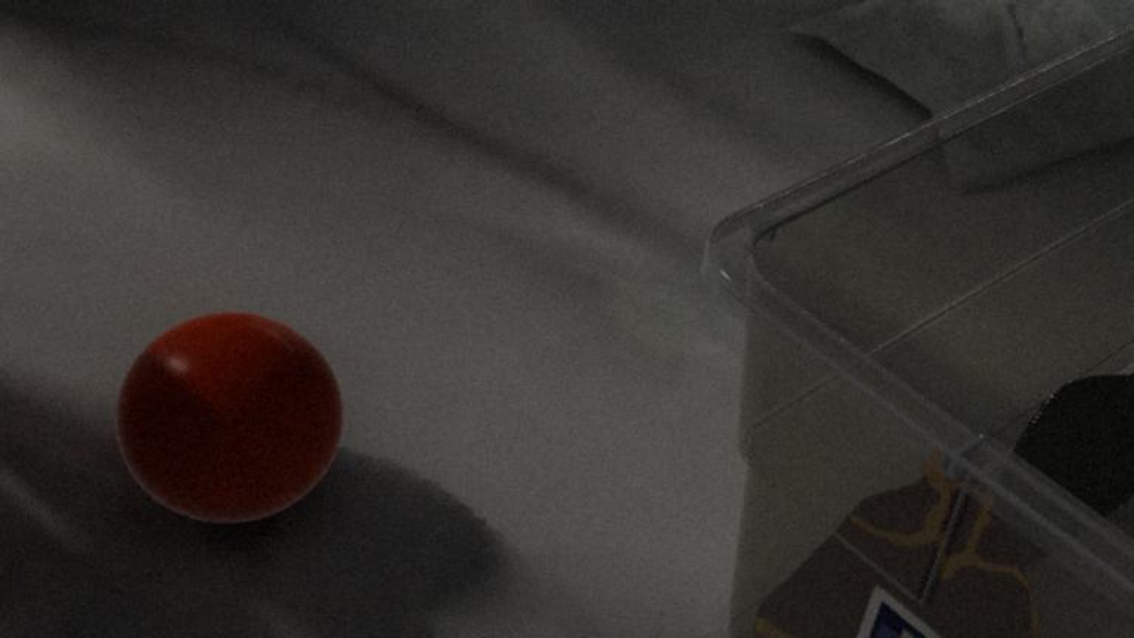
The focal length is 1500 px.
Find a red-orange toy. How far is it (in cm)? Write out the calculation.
Location: (257, 395)
Edge pixels: (115, 417), (344, 417)
Size in pixels = 344 - 115 = 229 px
True size ≈ 5.2 cm
Distance from the camera = focal length × true size / size in pixels = 1500 × 5.2 / 229 = 34.1 cm
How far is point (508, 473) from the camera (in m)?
0.393
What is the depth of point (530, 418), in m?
0.410
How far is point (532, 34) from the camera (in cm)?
57.1
